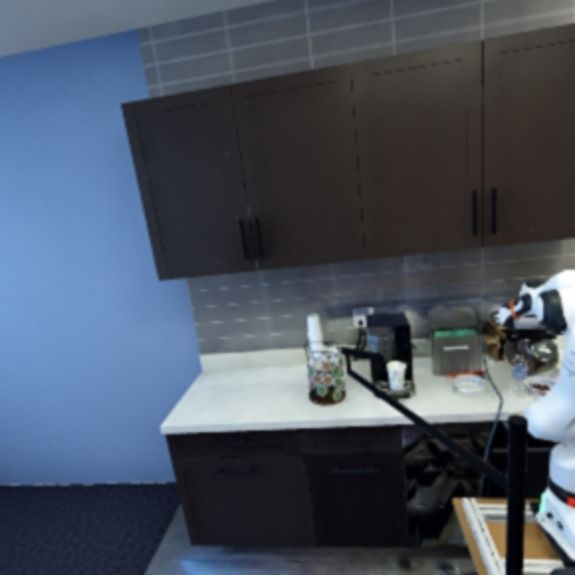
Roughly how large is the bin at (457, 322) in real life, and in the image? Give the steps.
Physical size ≈ 34.0 cm
Opposite edges: (454, 307), (459, 372)
Apparent size = √((459 − 454)² + (372 − 307)²) = 65 px
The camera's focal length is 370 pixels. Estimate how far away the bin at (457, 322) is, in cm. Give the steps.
Distance = focal length × physical size ÷ apparent size = 370 × 34.0 ÷ 65 = 193.5 cm
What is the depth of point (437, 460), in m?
1.701
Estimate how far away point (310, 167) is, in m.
1.686
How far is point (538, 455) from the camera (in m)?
1.608
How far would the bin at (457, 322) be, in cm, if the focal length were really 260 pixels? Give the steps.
Distance = focal length × physical size ÷ apparent size = 260 × 34.0 ÷ 65 = 136.0 cm
